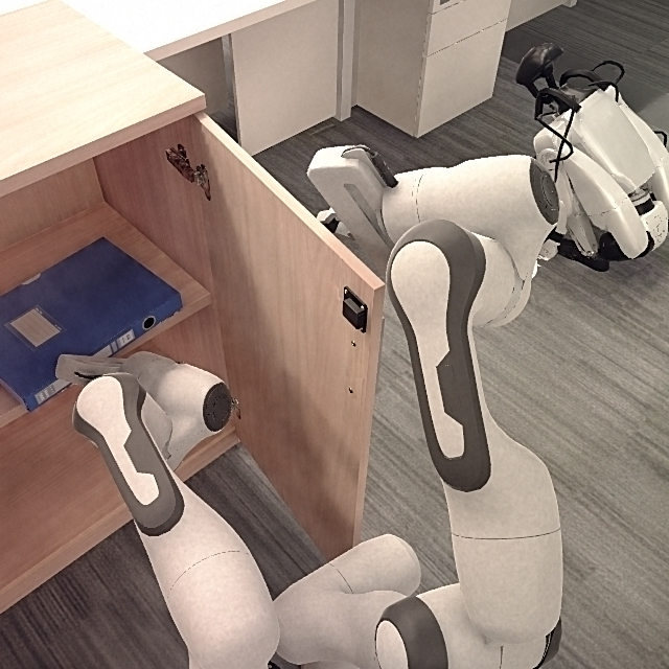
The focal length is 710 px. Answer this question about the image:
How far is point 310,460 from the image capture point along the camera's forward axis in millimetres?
1242

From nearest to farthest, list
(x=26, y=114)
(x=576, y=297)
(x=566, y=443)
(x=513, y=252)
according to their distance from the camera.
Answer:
(x=513, y=252) → (x=26, y=114) → (x=566, y=443) → (x=576, y=297)

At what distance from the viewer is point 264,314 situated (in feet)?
3.67

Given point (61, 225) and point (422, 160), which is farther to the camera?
point (422, 160)

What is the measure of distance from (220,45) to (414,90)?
2.229 ft

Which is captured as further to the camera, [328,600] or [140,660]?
[140,660]

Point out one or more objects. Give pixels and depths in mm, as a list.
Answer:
- cabinet door (329, 319): 917 mm

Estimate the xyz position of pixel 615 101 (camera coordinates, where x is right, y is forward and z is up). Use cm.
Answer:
(78.6, 200.2, 65.2)

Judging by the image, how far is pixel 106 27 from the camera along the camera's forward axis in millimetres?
1429

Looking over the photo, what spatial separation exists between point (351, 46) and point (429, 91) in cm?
30.6

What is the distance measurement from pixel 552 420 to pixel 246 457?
0.74 m

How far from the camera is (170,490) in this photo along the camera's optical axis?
83.1 centimetres

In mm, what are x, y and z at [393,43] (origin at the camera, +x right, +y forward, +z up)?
(194, 2342, 954)

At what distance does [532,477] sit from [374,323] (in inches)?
9.78

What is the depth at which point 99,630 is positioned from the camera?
4.515 ft

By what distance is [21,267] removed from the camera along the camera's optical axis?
135.8 centimetres

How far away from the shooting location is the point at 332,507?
125.1 centimetres

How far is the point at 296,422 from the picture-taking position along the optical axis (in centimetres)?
122.0
